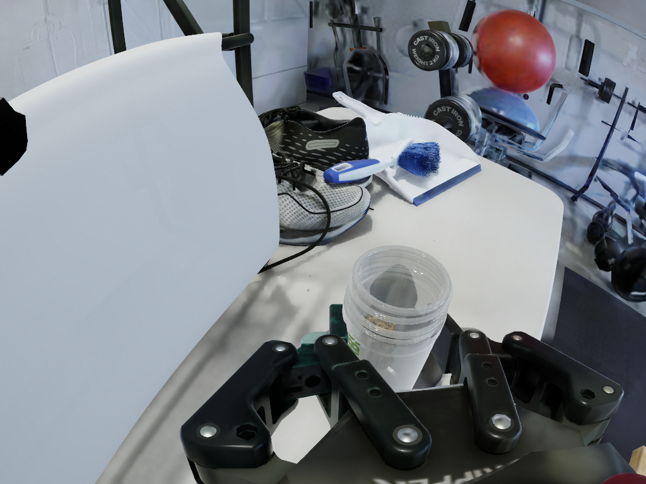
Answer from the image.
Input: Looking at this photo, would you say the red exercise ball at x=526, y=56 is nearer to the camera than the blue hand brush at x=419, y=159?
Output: No
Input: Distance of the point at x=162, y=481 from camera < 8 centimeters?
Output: No
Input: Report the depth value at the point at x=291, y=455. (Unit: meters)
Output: 0.210 meters
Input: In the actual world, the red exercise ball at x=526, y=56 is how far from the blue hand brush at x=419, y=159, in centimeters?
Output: 158.6 centimeters
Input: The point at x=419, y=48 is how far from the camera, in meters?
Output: 0.776 meters
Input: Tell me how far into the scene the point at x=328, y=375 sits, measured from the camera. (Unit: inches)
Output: 3.9 inches
